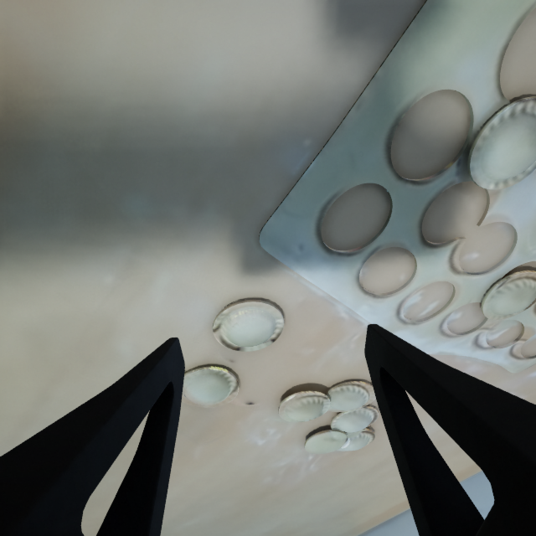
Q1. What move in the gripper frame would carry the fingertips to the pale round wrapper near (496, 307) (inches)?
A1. right by 7 in; down by 3 in; forward by 4 in

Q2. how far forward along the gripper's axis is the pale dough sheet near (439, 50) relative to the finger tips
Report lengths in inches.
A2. 3 in

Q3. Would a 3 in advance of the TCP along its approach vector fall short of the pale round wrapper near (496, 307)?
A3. yes

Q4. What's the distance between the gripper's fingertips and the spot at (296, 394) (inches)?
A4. 7 in

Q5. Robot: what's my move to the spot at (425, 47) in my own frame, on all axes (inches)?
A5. right by 3 in; up by 4 in; forward by 3 in

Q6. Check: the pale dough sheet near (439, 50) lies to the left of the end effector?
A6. no

